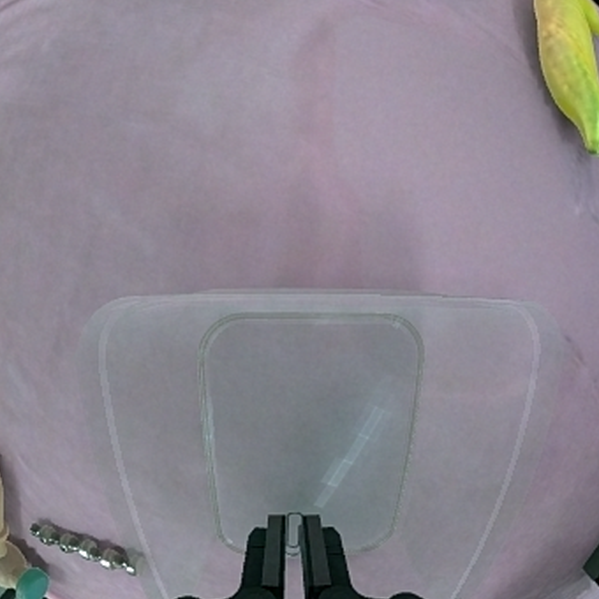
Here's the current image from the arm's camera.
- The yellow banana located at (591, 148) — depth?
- 10 cm.
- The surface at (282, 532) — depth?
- 9 cm.
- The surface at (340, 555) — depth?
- 8 cm.
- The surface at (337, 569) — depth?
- 7 cm.
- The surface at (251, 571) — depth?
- 7 cm.
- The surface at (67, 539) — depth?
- 10 cm.
